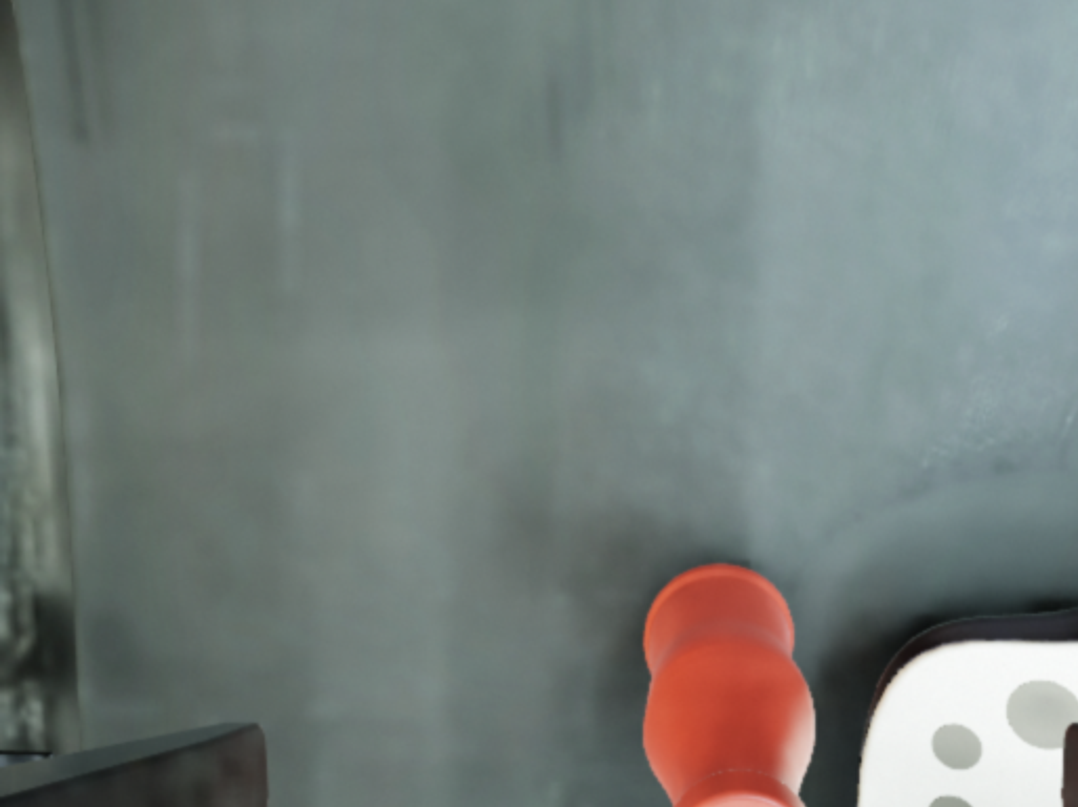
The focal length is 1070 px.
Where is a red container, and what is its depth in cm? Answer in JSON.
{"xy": [723, 654], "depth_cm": 17.5}
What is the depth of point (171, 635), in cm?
21.7
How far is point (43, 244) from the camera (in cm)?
20.6
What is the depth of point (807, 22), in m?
0.198
